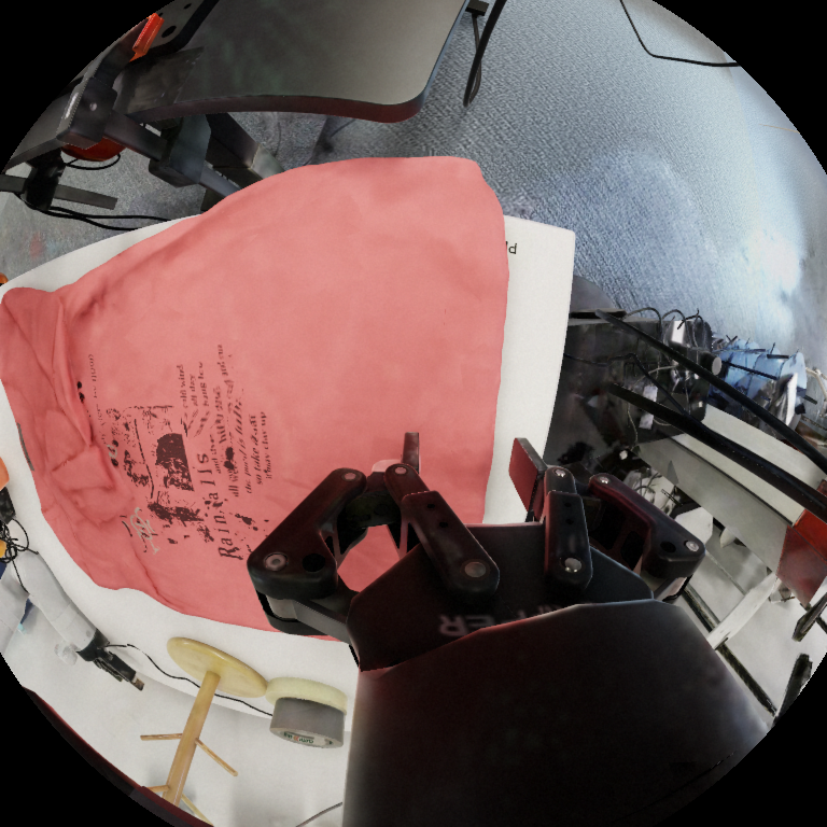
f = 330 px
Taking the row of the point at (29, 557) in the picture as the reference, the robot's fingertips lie above it.
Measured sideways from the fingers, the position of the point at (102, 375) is 27 cm left.
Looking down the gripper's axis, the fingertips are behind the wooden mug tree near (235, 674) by 1 cm.
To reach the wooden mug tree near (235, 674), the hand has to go left.
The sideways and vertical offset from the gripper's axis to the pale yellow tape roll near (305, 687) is 17 cm left and 36 cm down.
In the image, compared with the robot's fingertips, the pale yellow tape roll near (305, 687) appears lower.
